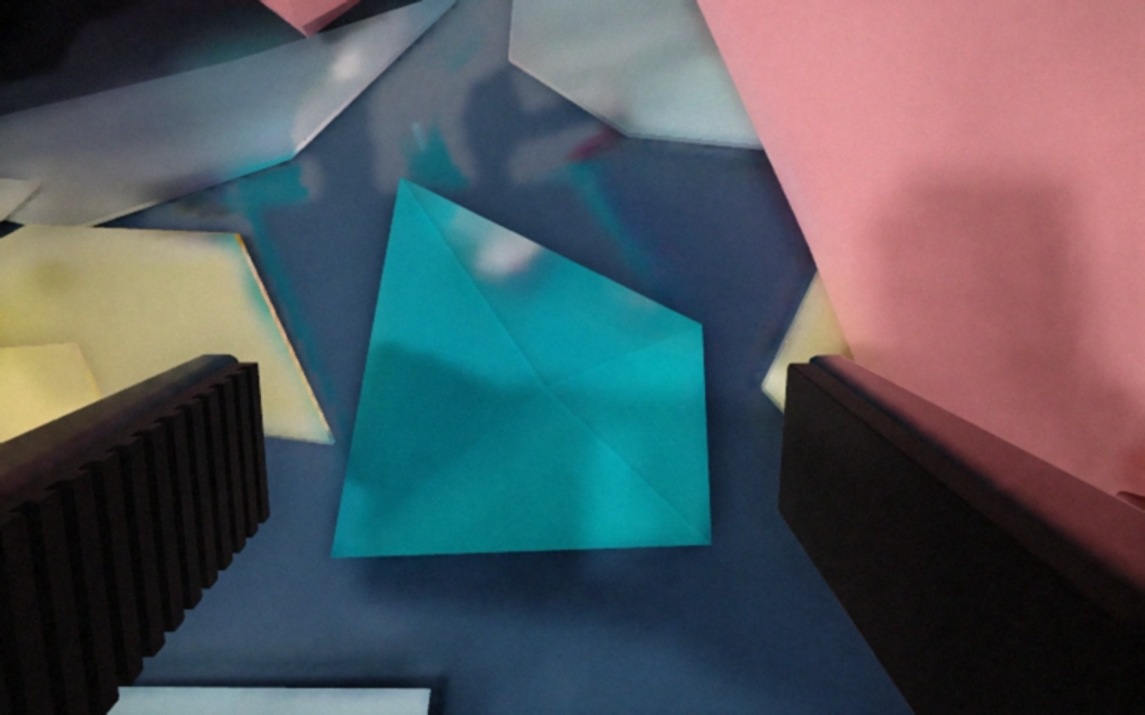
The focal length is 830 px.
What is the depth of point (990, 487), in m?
0.062
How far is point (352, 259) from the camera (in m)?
0.141
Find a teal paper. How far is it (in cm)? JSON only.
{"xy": [558, 402], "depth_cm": 12.9}
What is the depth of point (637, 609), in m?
0.130
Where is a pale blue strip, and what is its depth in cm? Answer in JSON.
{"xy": [155, 160], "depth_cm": 14.2}
